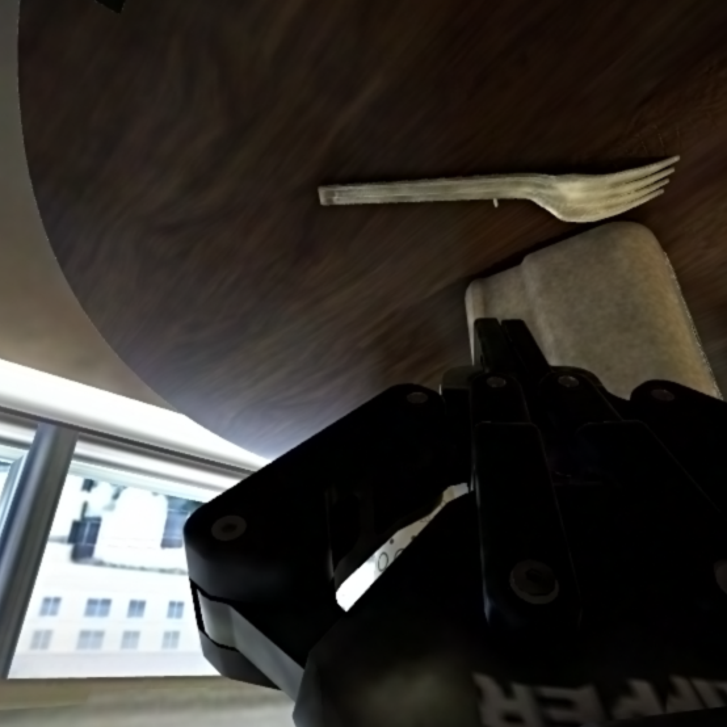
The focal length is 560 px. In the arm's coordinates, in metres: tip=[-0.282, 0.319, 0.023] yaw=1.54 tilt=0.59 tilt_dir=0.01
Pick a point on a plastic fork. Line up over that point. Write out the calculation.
Plastic fork: at (597, 189)
Spot straight below the gripper: (465, 147)
Gap right in the image ≈ 0.052 m
Gap up in the image ≈ -0.011 m
Image right, in the arm's axes = (cos(yaw), sin(yaw)) = (cos(1.54), sin(1.54)) = (0.031, 1.000)
Image up, in the arm's axes = (-sin(yaw), cos(yaw)) = (-1.000, 0.031)
Move = gap right × image right + gap up × image up = 0.052 × (0.031, 1.000) + (-0.011) × (-1.000, 0.031) = (0.013, 0.052) m
New position = tip + move = (-0.282, 0.319) + (0.013, 0.052) = (-0.269, 0.371) m
Distance to move = √(0.013² + 0.052²) = 0.054 m
Lined up already (within 0.02 m)? 0.054 ≥ 0.02, so no
